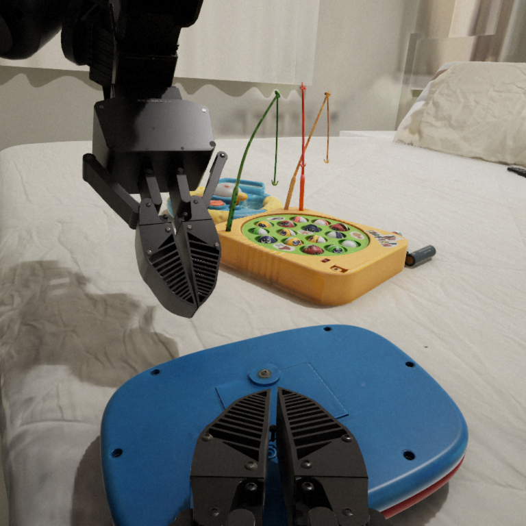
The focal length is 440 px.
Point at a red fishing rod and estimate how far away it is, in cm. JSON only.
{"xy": [301, 204], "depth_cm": 54.6}
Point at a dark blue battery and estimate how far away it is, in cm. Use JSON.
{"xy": [422, 253], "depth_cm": 48.5}
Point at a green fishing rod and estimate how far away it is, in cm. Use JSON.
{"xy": [235, 193], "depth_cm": 44.0}
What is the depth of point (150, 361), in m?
0.308
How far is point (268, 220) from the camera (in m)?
0.511
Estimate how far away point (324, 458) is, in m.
0.139
